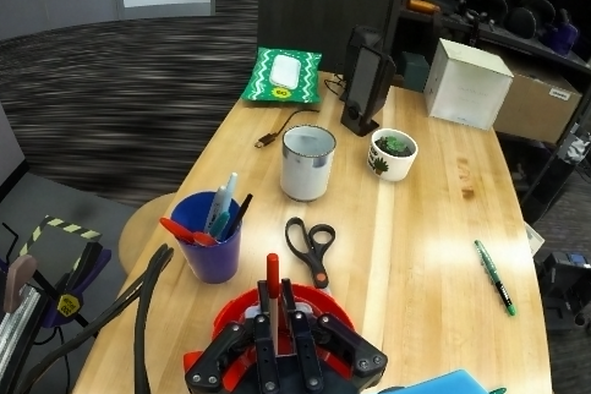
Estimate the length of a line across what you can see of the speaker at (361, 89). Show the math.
Physical size ~ 7.3 cm
Edge pixels: (348, 86), (386, 96)
Size in pixels = sqrt((386 - 348)**2 + (96 - 86)**2) = 39 px
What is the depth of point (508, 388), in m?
0.346
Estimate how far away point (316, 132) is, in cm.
51.1
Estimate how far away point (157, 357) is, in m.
0.351
